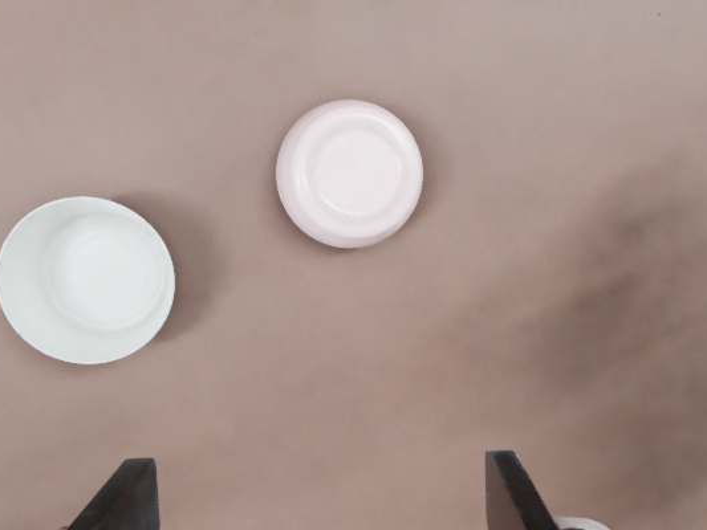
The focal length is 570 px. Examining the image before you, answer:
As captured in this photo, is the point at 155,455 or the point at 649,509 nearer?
the point at 155,455

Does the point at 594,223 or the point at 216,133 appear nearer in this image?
the point at 216,133

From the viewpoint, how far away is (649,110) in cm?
49.1

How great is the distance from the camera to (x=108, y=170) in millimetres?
446

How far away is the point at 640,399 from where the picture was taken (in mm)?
524

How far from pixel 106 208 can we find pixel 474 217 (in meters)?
0.291

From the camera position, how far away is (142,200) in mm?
452

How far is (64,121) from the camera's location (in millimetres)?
438

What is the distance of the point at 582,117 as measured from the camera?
1.589ft

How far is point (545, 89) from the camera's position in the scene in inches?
18.81

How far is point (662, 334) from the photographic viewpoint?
51.8cm

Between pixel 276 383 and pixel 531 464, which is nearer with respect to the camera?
pixel 276 383

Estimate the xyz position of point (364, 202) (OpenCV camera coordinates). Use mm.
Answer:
(8, -47, 424)

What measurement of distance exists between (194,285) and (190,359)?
62mm

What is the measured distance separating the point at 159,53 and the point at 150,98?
3.5cm

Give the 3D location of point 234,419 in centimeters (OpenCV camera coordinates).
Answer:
(-10.0, 12.9, 48.2)

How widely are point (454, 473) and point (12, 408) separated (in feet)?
1.217
